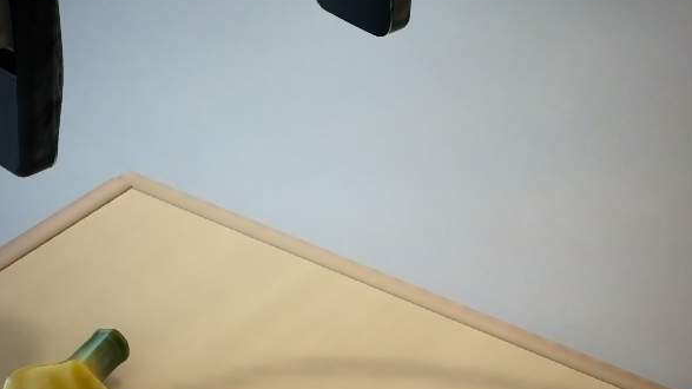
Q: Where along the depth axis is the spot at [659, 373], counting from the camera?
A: Roughly 67.5 centimetres from the viewpoint.
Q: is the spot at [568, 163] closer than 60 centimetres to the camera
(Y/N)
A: N
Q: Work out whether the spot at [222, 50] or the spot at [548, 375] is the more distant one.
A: Probably the spot at [222, 50].
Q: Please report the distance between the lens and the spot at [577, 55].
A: Estimated at 86.8 centimetres.
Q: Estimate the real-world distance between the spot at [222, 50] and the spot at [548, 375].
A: It's about 31.5 centimetres.
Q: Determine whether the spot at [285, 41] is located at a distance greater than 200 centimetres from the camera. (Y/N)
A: N
